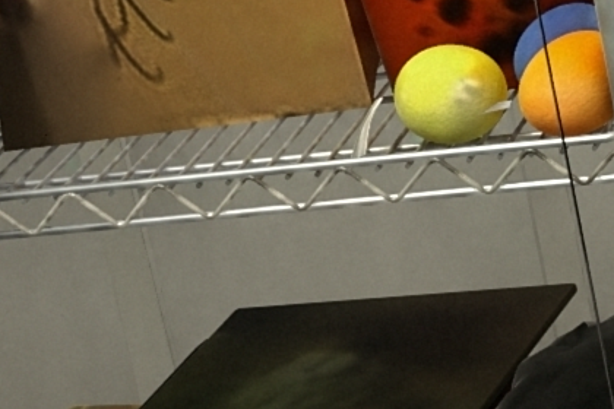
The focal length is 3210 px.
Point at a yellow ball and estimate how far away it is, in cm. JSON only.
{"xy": [439, 91], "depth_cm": 198.7}
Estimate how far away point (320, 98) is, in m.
2.120
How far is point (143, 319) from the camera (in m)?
3.375
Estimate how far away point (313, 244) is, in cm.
330.0
